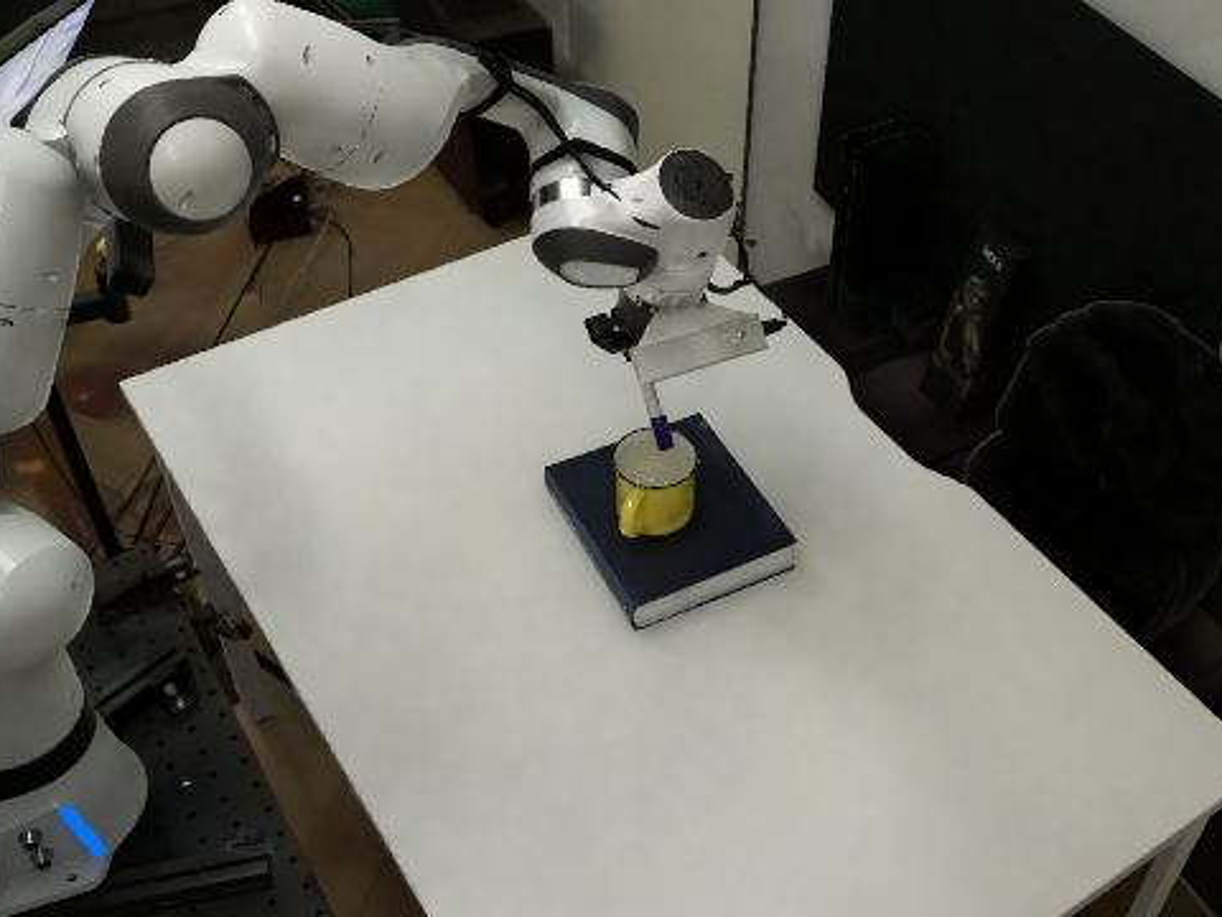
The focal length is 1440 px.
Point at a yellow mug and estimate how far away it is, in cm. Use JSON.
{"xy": [665, 490], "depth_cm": 157.5}
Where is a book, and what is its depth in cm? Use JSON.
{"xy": [650, 574], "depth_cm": 159.2}
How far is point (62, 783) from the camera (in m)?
1.16
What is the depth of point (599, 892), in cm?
137.3
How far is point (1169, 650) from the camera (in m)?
1.87
